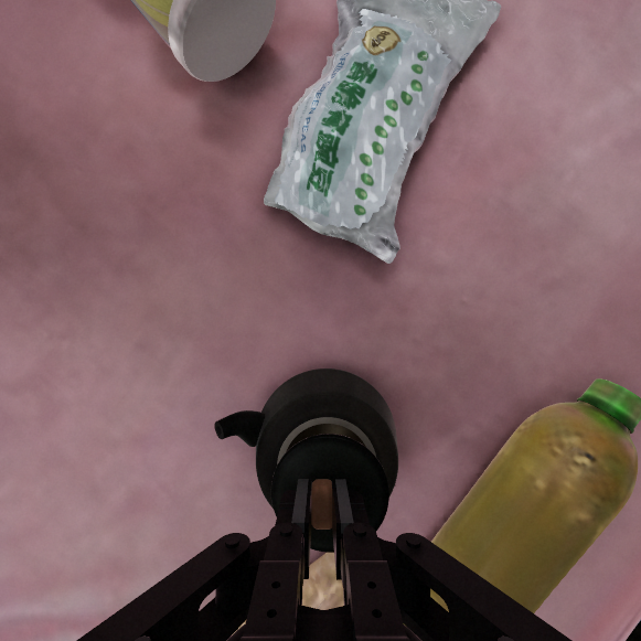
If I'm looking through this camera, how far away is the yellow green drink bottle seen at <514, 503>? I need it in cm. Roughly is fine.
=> Approximately 21 cm
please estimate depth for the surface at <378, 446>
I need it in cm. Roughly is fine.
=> Approximately 21 cm
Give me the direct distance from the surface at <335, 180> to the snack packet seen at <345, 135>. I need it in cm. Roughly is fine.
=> Approximately 3 cm
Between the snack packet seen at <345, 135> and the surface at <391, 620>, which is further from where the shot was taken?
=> The snack packet seen at <345, 135>
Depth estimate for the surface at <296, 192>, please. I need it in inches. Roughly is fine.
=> Approximately 9 in
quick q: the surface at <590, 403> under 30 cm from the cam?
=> Yep
